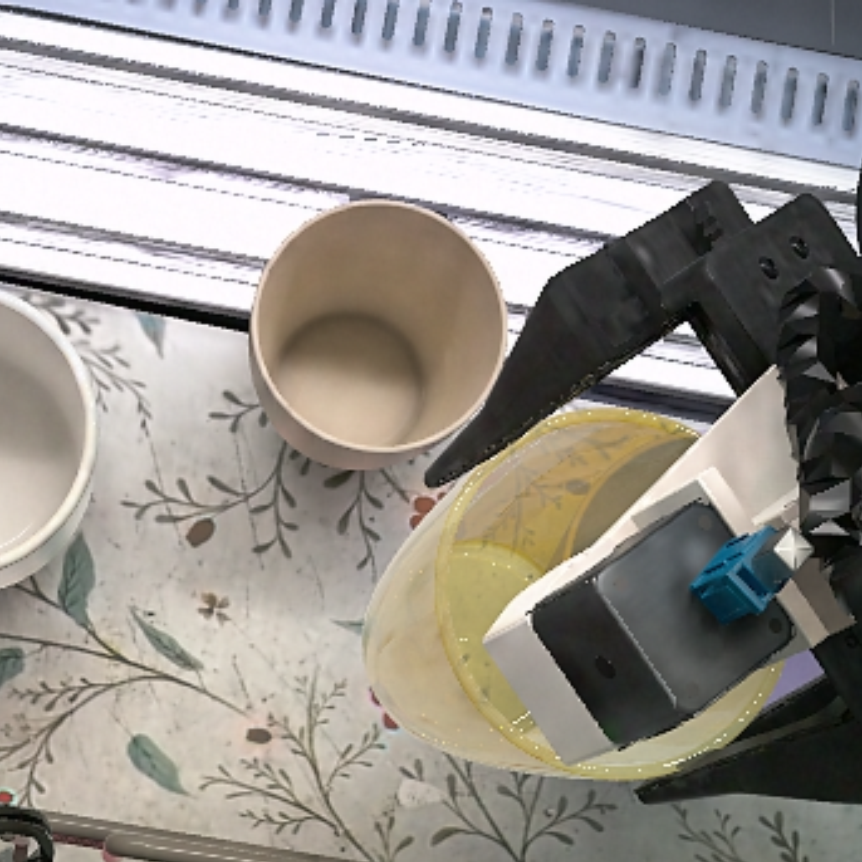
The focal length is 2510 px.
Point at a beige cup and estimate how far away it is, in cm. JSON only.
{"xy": [358, 325], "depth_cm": 85.5}
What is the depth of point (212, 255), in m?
0.868
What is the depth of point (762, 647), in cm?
44.1
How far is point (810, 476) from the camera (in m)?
0.435
